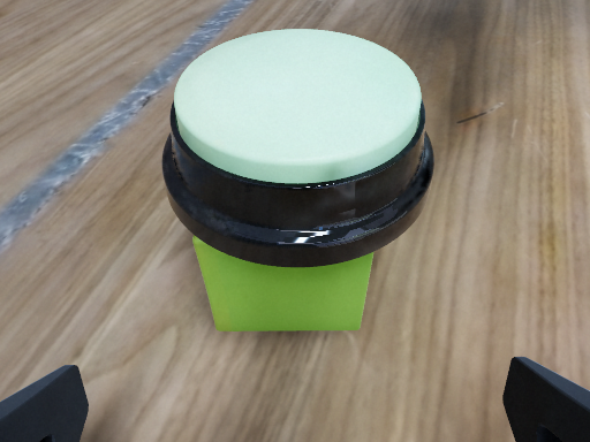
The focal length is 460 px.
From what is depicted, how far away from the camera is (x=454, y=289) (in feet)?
0.612

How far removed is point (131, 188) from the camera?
23.0 cm

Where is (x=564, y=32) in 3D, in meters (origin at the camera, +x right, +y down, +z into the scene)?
(0.197, -0.138, 0.336)

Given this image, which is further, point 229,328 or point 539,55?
point 539,55

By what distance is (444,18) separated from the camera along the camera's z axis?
354mm

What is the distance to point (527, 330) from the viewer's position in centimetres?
17.4

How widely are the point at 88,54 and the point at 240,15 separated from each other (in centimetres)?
11.9

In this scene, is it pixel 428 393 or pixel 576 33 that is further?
pixel 576 33

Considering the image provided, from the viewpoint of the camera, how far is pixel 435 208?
0.217 m

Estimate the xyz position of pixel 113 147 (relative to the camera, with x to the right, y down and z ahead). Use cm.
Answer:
(-9.9, -4.0, 25.2)

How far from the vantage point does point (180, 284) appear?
19.0 cm

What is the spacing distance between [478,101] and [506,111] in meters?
0.017

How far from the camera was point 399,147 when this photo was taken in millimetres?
122

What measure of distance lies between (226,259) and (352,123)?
0.057 metres

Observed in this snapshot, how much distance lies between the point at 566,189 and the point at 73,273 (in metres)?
0.232

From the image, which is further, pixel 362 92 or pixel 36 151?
pixel 36 151

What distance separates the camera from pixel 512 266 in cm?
19.4
